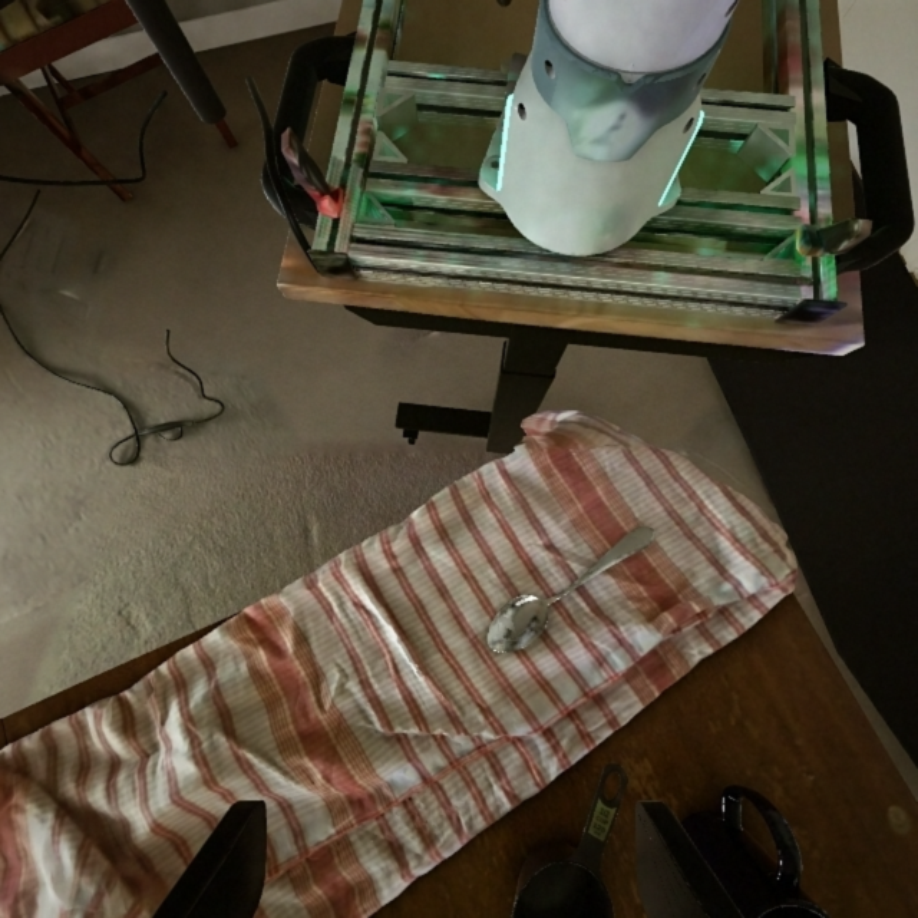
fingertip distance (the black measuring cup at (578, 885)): 401mm
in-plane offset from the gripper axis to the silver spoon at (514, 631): 55mm right, 58mm down
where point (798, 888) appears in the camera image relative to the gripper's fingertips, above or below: below
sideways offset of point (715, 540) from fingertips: 261mm right
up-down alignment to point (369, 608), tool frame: 39mm down
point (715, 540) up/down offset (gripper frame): 28mm up
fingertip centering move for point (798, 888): 244mm right, 205mm down
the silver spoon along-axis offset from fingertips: 291mm
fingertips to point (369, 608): 315mm
